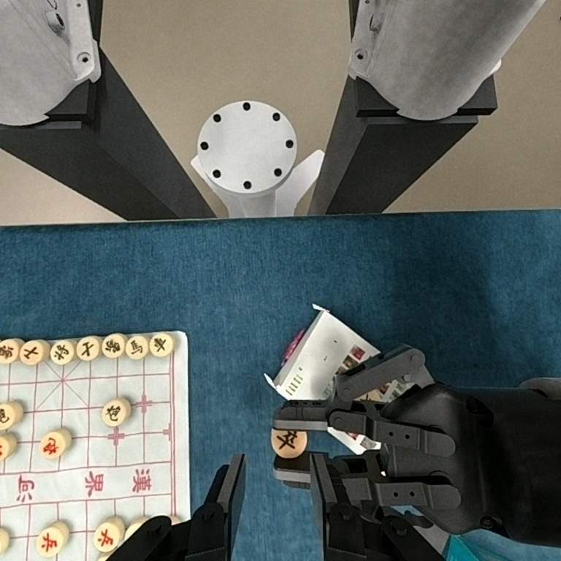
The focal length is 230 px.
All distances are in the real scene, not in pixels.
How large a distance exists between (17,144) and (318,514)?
1.708ft

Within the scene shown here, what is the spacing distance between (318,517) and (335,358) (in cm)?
14.2

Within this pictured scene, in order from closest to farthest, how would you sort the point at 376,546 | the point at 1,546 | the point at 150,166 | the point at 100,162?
the point at 376,546 < the point at 1,546 < the point at 100,162 < the point at 150,166

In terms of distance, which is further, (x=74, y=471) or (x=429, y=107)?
(x=429, y=107)

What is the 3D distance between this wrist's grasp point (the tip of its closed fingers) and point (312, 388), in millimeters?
113

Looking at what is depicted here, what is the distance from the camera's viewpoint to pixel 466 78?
0.819 feet

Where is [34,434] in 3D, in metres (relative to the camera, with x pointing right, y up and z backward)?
(-0.259, -0.162, -0.247)

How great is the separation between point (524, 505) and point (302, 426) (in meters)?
0.11

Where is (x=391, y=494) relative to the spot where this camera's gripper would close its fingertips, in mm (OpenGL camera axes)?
(66, -15, -7)

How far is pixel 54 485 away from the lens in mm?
240

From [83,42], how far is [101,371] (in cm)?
39.8

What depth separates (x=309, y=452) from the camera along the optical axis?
0.560ft

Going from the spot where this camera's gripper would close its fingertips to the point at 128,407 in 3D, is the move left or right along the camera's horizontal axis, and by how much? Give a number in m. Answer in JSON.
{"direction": "left", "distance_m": 0.158}

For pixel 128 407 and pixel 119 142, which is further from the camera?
pixel 119 142

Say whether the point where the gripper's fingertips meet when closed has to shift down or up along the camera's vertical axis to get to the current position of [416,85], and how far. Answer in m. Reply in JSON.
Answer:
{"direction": "up", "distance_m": 0.326}

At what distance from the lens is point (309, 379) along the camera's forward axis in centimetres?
23.8

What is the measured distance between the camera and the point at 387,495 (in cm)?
13.7

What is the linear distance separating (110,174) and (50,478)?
414mm

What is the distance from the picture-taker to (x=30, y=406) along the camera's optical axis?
0.821 ft

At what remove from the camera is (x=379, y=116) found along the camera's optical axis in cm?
29.6

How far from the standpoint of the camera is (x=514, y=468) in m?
0.12

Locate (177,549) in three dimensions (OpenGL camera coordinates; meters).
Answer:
(-0.037, -0.097, -0.084)

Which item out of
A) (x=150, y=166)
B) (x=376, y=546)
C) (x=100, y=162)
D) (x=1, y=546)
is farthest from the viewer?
(x=150, y=166)

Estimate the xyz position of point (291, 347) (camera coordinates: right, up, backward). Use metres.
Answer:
(0.012, -0.073, -0.256)

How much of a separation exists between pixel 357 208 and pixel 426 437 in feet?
1.63

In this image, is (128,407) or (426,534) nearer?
(426,534)

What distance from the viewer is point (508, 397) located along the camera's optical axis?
13.9 cm
